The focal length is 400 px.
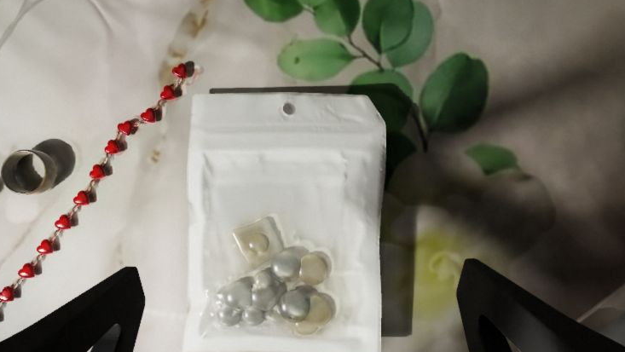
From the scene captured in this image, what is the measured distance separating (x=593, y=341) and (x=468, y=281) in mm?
39

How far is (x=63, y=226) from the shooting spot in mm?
163

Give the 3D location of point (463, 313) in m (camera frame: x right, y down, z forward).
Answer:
(0.042, 0.038, 0.111)

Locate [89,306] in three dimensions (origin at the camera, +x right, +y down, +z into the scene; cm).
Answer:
(-4.8, 2.8, 8.7)

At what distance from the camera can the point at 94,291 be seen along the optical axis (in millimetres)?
94

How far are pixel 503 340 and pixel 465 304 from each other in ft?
0.042

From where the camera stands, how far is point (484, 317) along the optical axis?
0.101 metres

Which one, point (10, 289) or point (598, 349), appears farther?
point (10, 289)

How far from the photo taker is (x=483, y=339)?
10.0 cm

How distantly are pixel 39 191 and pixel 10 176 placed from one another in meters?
0.014

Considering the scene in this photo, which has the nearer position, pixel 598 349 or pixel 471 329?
pixel 598 349

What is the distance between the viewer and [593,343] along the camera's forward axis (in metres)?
0.069

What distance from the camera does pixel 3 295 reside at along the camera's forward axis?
162 mm

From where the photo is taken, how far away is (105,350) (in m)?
0.099

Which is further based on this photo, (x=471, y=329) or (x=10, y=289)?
(x=10, y=289)

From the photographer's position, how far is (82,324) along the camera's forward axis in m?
0.085

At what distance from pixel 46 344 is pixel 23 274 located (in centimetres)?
11.1
